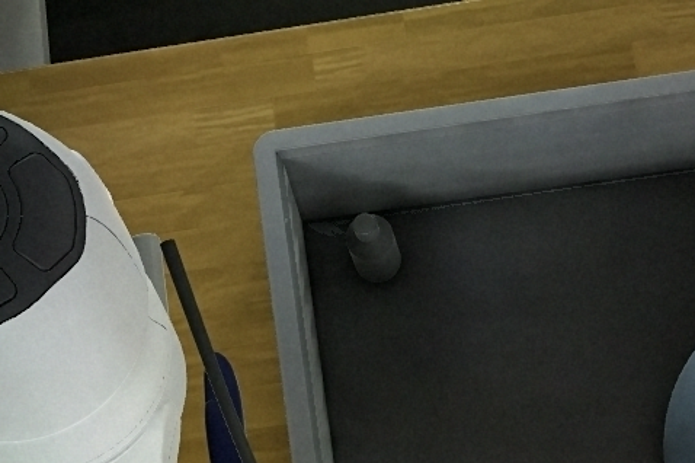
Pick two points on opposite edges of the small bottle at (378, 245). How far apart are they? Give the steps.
Physical size ≈ 2.8 cm
Endpoints: (350, 255), (395, 240)
Apparent size = √((395 − 350)² + (255 − 240)²) = 47 px
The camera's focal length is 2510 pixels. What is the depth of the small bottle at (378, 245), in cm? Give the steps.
Depth = focal length × physical size / apparent size = 2510 × 2.8 / 47 = 149.5 cm
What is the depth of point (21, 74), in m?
1.576
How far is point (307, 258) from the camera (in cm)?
151.1
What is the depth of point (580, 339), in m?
1.482
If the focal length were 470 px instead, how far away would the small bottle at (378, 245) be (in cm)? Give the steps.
Depth = focal length × physical size / apparent size = 470 × 2.8 / 47 = 28.0 cm
